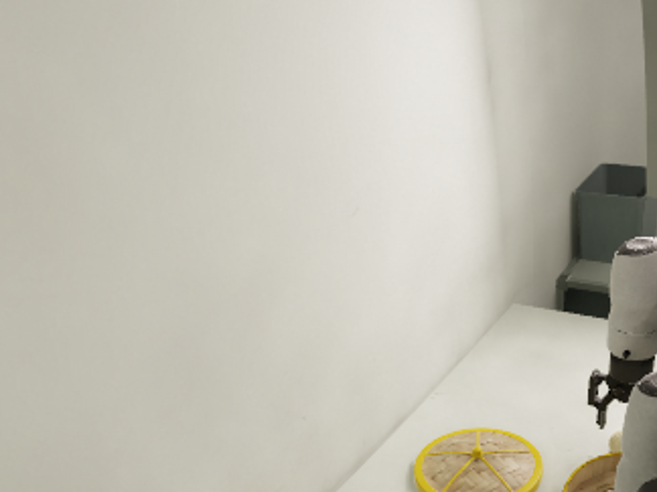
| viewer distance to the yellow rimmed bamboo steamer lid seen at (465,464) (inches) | 47 |
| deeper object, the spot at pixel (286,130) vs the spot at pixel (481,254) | spot at pixel (481,254) |
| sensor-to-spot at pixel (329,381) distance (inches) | 46 |
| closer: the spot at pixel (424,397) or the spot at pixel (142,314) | spot at pixel (142,314) |
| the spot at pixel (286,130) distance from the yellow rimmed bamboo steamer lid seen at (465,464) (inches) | 24 |
